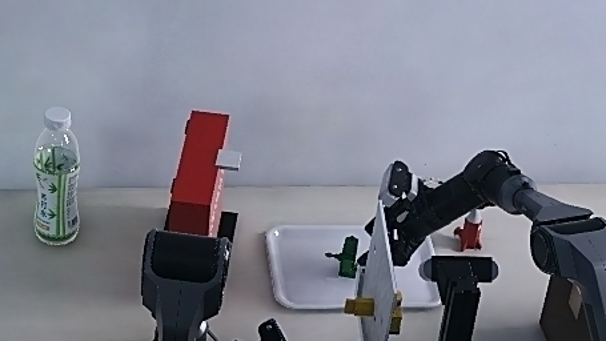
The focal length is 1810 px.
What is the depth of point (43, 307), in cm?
269.1
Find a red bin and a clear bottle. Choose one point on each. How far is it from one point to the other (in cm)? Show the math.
Red bin: pixel (199, 189), depth ≈ 260.5 cm
Clear bottle: pixel (48, 164), depth ≈ 269.6 cm
Difference across the image ≈ 22.8 cm
Depth difference = 269.6 - 260.5 = 9.1 cm
Total distance = √(difference across the image² + depth difference²) = √(22.8² + 9.1²) = 24.5 cm
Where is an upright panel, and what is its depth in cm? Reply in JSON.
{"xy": [380, 276], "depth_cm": 246.4}
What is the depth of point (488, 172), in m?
2.574
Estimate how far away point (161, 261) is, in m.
2.067
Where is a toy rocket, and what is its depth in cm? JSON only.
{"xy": [473, 240], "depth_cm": 283.3}
